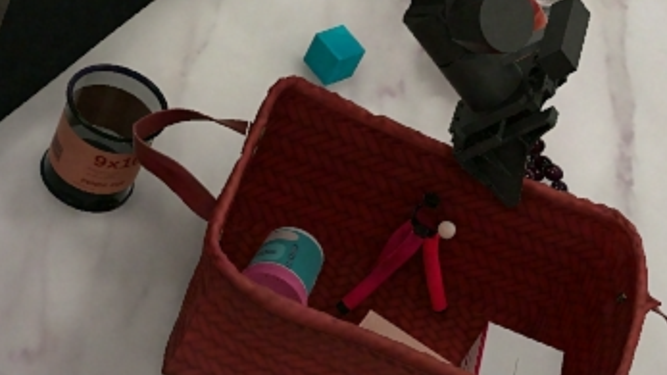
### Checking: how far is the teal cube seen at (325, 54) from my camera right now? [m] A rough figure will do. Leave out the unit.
2.2

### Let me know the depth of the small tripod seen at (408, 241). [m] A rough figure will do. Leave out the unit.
2.0

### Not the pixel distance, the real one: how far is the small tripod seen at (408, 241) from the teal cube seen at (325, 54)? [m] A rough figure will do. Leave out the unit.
0.3

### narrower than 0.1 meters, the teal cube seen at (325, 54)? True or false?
True

